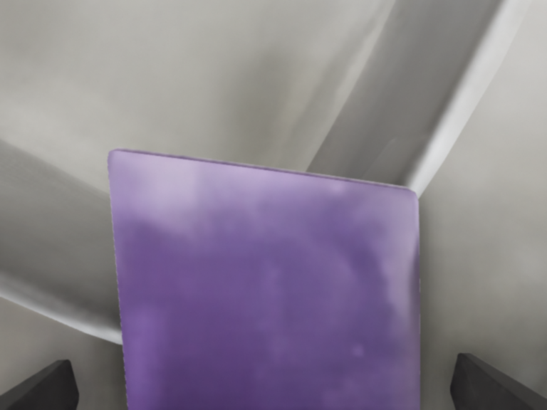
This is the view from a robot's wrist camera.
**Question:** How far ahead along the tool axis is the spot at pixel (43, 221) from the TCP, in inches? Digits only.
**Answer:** 2.6

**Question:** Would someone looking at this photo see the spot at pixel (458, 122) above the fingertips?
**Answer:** Yes

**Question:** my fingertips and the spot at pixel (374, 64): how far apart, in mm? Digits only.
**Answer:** 156

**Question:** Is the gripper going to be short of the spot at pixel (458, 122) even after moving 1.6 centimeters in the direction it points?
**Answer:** Yes

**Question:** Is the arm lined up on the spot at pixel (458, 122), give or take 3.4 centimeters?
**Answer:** No

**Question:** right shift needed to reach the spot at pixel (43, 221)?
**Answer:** No

